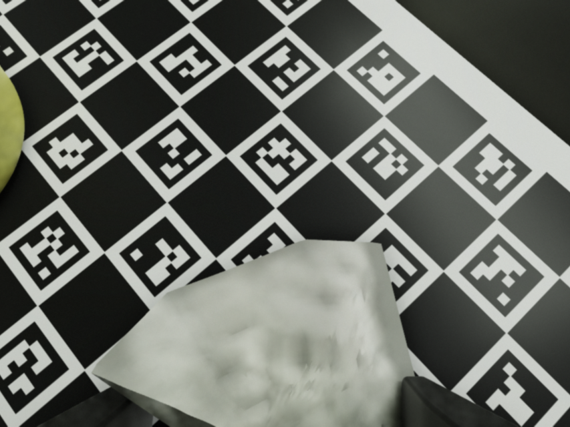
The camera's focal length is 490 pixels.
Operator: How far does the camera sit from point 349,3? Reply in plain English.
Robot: From the lens, point 349,3 is about 147 mm away.
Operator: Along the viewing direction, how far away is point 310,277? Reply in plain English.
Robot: Seen from the camera, point 310,277 lies at a depth of 103 mm.
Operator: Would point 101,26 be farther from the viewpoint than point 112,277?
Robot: Yes.
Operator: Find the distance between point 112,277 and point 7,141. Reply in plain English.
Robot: As the crow flies, point 112,277 to point 7,141 is 42 mm.
